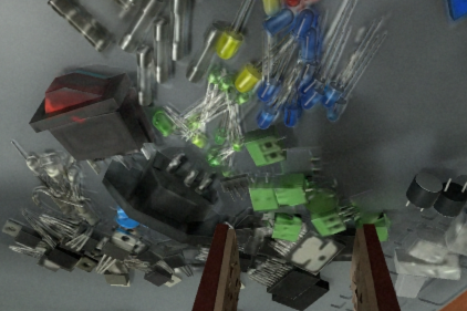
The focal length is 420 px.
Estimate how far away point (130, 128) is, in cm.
14.5
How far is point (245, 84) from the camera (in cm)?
14.0
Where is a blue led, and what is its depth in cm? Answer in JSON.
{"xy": [267, 117], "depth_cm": 14.9}
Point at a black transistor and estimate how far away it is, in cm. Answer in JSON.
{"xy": [177, 259], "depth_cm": 20.4}
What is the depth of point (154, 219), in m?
0.161
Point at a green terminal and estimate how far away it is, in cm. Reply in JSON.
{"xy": [260, 144], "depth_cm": 15.4}
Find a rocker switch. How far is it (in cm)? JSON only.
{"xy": [104, 120], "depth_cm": 14.1}
